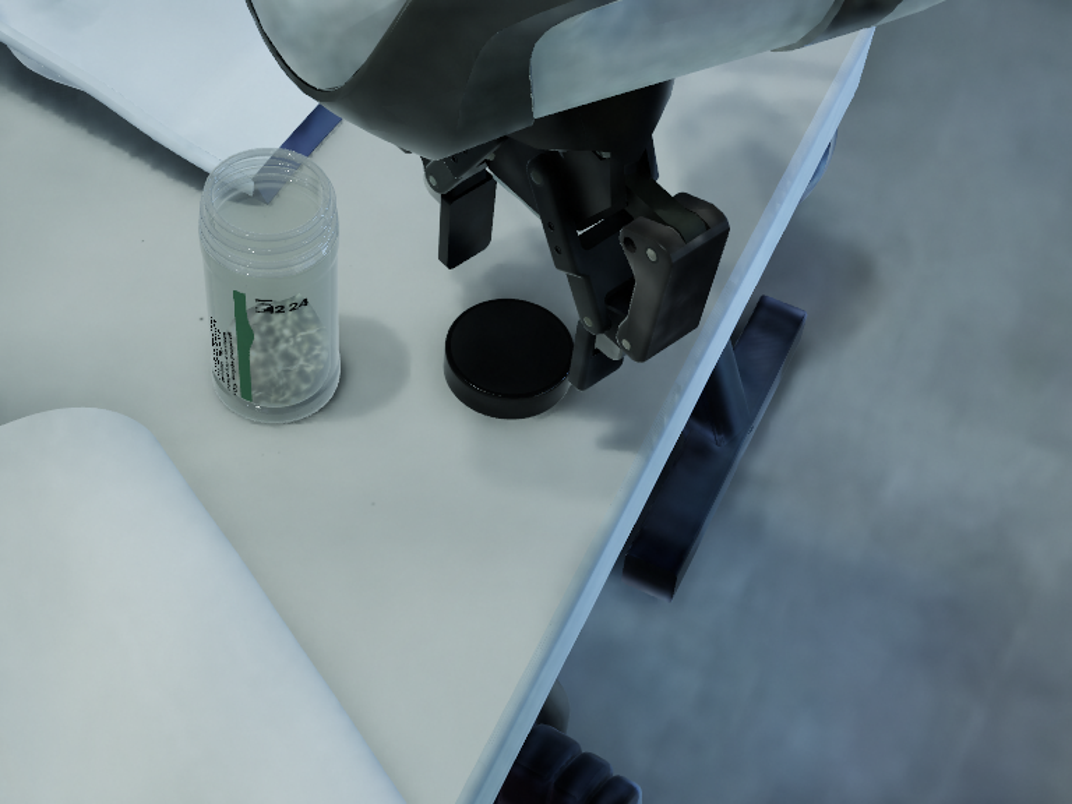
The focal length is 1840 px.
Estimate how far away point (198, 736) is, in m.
0.55
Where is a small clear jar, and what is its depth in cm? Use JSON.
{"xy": [246, 244], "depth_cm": 60.8}
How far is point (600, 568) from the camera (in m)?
0.68
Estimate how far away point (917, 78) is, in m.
2.13
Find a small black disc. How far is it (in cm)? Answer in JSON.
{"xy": [487, 359], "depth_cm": 69.4}
